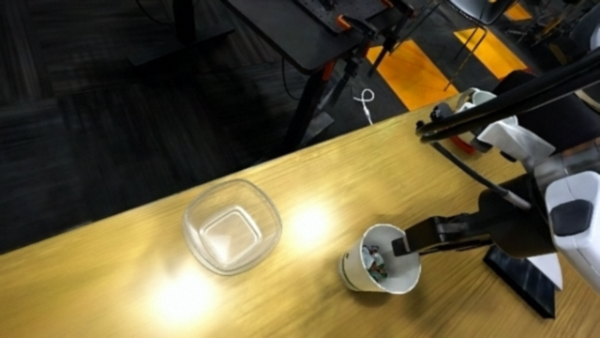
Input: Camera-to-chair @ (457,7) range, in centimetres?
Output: 168.9 centimetres
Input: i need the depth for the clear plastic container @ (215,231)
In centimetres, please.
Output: 40.9 centimetres
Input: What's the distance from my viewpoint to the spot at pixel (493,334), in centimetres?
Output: 45.9 centimetres
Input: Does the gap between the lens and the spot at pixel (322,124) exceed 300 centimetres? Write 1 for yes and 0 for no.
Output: 0
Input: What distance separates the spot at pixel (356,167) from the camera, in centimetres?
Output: 54.9 centimetres
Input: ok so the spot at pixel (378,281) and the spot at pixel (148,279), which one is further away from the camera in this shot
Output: The spot at pixel (378,281)
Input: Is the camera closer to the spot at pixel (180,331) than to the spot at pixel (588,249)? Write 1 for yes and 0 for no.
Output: 0
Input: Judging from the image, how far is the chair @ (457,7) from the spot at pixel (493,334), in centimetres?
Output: 189.5 centimetres
